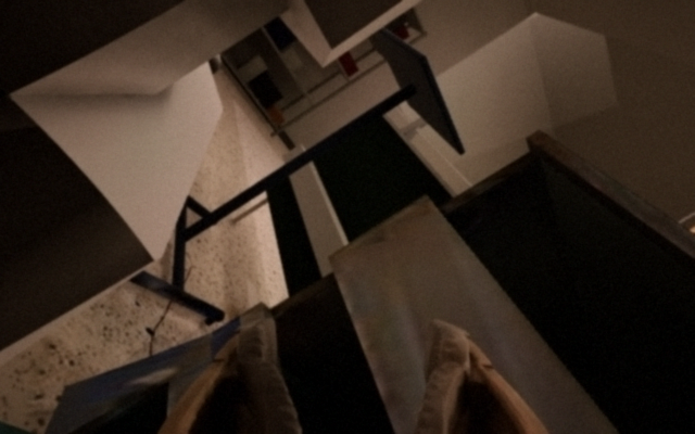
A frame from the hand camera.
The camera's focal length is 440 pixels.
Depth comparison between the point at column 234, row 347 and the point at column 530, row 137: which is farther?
point at column 530, row 137
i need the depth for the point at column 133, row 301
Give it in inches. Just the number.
42.3
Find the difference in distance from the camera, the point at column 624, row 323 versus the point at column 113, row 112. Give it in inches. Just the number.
20.5
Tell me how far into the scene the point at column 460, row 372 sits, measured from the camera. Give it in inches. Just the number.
5.2
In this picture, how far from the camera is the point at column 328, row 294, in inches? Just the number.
20.4
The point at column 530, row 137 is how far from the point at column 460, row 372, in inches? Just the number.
16.3
